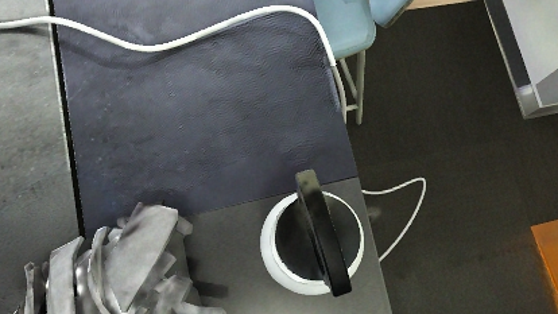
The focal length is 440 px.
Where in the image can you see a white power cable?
(171, 45)

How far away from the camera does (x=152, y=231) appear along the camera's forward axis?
469 millimetres

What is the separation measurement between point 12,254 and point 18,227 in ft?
0.105

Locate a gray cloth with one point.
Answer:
(104, 303)

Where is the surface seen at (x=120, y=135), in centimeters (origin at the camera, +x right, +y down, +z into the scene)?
(-20.3, -2.7, 60.3)

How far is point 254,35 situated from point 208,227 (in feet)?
0.919

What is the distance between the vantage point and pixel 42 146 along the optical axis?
23.33 inches

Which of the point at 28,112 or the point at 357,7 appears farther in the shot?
the point at 357,7

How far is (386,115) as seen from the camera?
1643 millimetres

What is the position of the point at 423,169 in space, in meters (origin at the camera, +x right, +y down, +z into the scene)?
(0.548, 0.045, 1.589)

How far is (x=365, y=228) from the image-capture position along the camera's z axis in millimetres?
570

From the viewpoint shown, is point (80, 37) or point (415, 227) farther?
point (415, 227)

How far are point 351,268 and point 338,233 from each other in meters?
0.045

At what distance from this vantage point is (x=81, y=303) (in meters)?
0.454

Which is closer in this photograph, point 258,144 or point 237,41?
point 258,144

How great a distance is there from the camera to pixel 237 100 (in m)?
0.619

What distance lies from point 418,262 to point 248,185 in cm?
110.9

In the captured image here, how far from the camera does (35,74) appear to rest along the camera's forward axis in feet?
2.027

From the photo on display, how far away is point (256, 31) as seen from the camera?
648mm
